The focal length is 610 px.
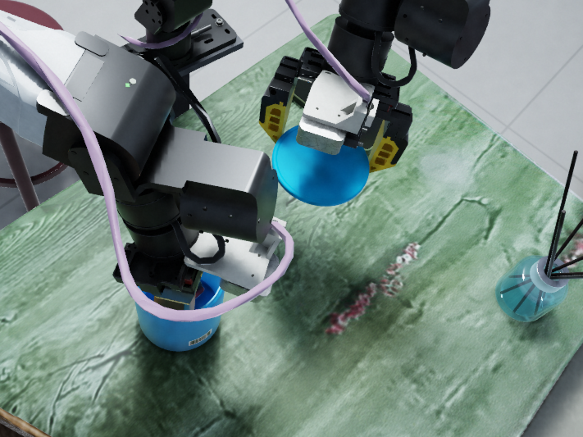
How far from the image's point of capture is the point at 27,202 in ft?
4.750

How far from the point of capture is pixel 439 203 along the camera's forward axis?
2.773ft

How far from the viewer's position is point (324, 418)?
0.685 metres

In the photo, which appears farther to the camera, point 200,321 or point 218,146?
point 200,321

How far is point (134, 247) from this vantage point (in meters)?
0.534

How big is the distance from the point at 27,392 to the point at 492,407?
0.521 m

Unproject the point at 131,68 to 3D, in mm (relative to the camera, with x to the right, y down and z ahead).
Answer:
(-104, -97, 394)

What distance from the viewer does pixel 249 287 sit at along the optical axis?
0.517 meters

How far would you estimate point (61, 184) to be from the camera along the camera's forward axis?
1612 mm

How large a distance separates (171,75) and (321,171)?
22.7 centimetres

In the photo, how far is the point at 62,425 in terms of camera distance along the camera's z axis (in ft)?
2.104

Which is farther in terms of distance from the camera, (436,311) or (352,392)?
(436,311)

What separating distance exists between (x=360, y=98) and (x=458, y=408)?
400 millimetres

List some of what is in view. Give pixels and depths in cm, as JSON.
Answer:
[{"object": "teal bottle", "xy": [532, 302], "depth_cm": 72.7}]

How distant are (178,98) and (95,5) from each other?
1.177 m

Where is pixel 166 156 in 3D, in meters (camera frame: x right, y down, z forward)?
(-0.088, -0.044, 0.429)

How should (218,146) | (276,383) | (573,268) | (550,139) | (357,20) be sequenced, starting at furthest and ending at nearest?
(550,139) → (573,268) → (276,383) → (357,20) → (218,146)

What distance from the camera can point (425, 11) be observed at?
1.641 ft
